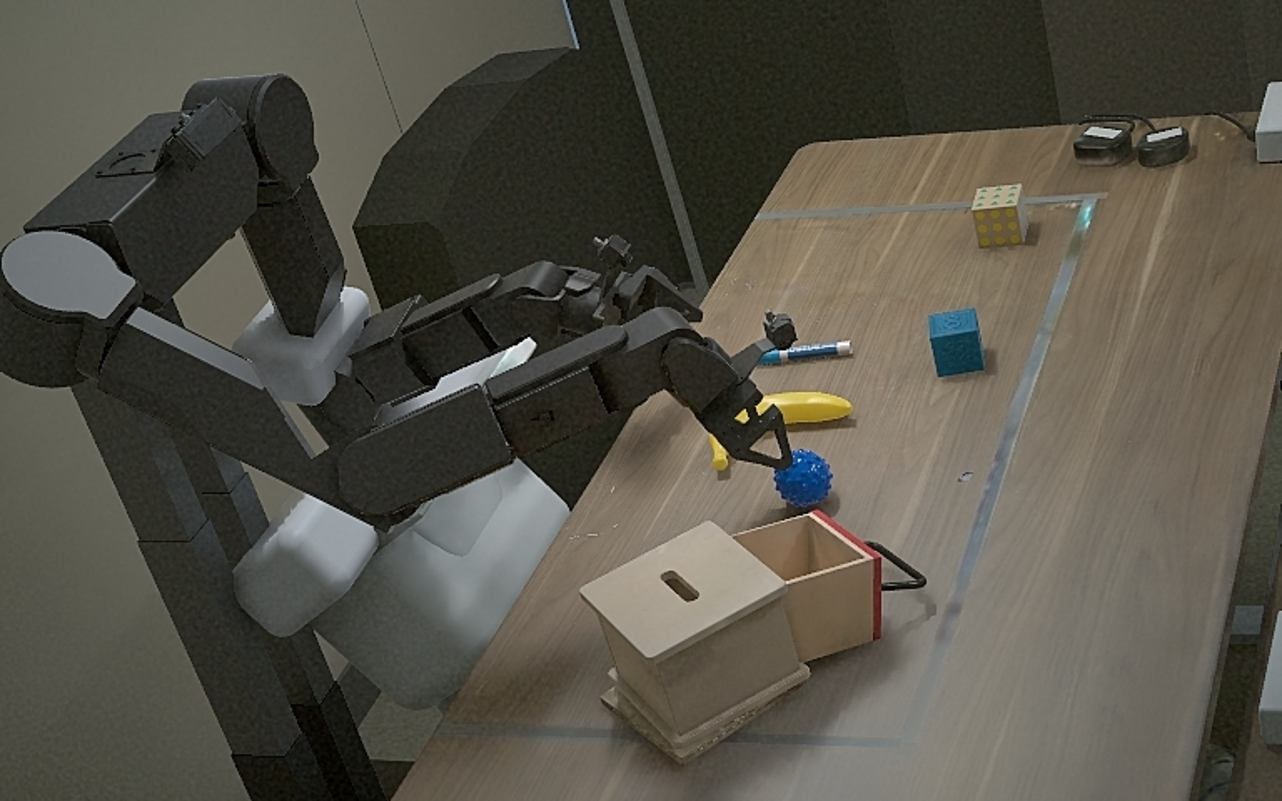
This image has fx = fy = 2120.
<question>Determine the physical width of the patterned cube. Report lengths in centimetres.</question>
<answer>7cm.</answer>
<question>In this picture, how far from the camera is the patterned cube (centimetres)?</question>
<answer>262cm.</answer>
